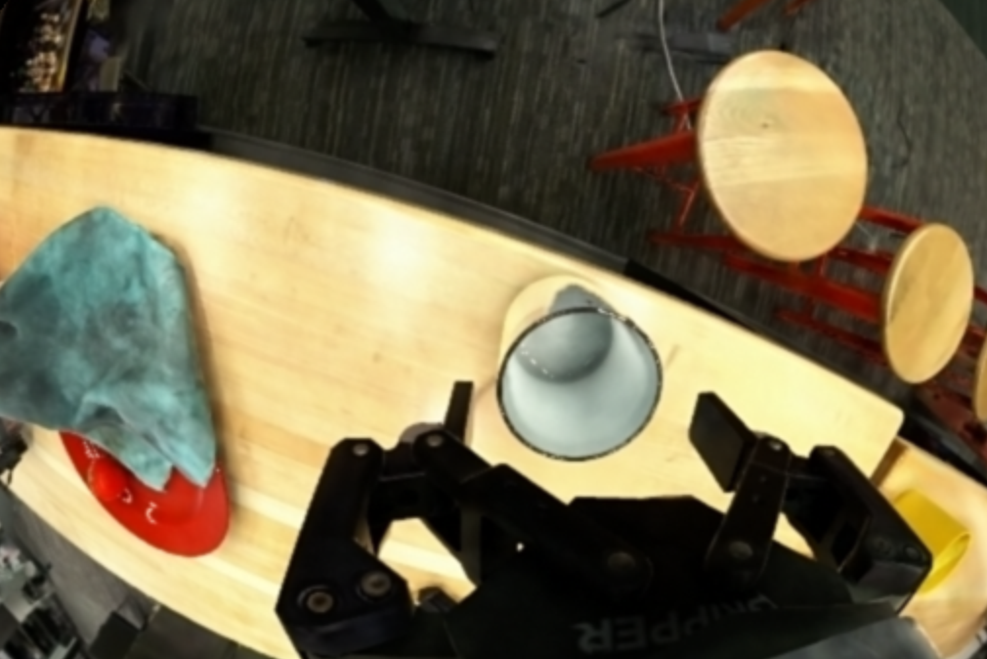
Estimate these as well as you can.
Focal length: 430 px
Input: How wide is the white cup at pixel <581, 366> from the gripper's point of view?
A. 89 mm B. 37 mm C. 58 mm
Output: A. 89 mm
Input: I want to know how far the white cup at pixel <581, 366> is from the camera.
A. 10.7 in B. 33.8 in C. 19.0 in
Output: A. 10.7 in
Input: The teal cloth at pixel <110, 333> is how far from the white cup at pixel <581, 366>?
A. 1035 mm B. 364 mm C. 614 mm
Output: B. 364 mm
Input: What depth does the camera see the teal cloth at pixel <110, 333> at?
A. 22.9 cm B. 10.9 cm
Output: A. 22.9 cm
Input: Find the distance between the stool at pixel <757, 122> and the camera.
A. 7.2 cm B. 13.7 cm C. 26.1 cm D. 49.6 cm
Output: D. 49.6 cm
